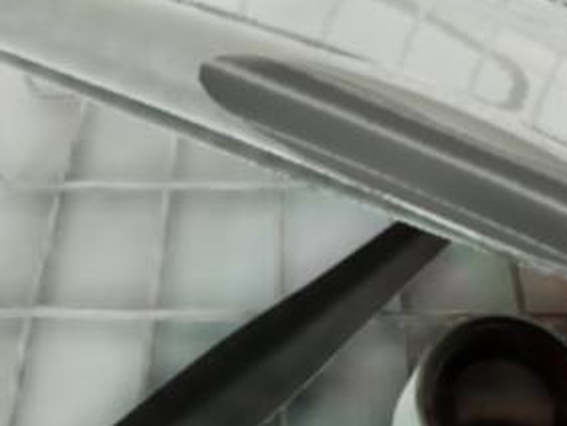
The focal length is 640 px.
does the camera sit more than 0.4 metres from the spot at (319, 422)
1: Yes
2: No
2
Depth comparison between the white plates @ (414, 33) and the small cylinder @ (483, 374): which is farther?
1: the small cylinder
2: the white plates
1
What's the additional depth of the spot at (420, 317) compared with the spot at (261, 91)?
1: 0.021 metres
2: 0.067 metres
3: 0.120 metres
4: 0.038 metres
3
